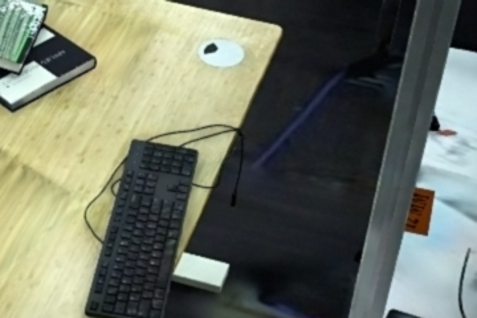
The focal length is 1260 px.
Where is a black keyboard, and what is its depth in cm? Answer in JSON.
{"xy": [162, 180], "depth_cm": 223.8}
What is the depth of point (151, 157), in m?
2.279
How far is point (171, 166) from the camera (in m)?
2.268
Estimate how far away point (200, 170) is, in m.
2.287
